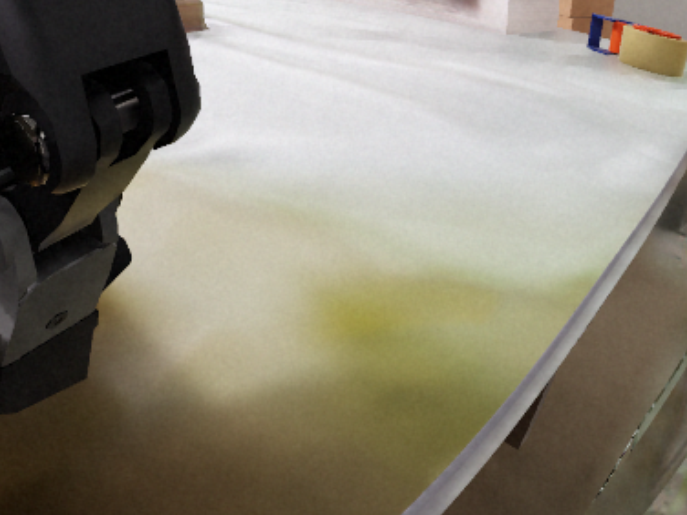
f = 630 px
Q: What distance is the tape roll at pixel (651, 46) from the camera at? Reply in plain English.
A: About 749mm from the camera.
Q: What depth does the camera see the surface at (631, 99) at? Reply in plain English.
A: Looks like 566mm.
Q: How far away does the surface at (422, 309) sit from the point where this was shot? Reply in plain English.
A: Estimated at 200mm.
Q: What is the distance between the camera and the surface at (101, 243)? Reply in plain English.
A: The depth is 86mm.
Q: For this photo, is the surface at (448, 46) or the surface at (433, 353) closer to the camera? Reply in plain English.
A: Pretty sure it's the surface at (433, 353).
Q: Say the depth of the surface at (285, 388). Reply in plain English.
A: 159mm.
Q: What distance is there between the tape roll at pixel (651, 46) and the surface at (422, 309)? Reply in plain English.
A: Approximately 733mm.
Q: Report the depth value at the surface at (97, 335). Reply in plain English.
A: It's 164mm away.
